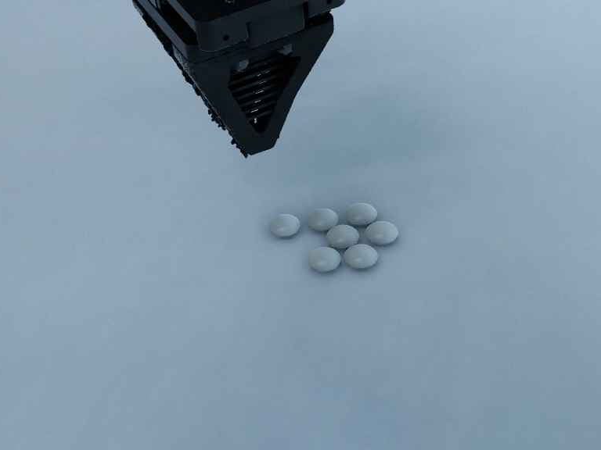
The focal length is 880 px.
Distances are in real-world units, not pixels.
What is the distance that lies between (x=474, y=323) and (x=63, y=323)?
0.199 meters

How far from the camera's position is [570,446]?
364mm

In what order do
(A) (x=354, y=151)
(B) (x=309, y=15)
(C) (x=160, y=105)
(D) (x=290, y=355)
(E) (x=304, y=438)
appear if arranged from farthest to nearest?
(C) (x=160, y=105), (A) (x=354, y=151), (D) (x=290, y=355), (E) (x=304, y=438), (B) (x=309, y=15)

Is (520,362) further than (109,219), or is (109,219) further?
(109,219)

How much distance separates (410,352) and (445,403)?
0.103ft

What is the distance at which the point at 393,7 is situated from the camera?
0.638 metres

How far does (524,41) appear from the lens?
59.3 centimetres

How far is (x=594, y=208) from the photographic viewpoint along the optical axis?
1.538ft

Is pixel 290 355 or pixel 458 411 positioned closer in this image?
pixel 458 411

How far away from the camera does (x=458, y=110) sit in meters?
0.541

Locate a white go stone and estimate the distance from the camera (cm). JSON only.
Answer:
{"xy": [282, 223], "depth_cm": 46.6}

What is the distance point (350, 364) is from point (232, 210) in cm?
12.5

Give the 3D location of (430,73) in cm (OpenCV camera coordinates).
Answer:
(8.4, -9.8, 57.2)

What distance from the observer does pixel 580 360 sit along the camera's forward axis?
39.6 cm

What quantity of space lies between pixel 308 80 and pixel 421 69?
0.074 m

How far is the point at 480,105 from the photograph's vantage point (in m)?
0.543

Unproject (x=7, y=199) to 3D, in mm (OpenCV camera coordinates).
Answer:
(-169, -15, 503)

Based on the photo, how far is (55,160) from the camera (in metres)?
0.528
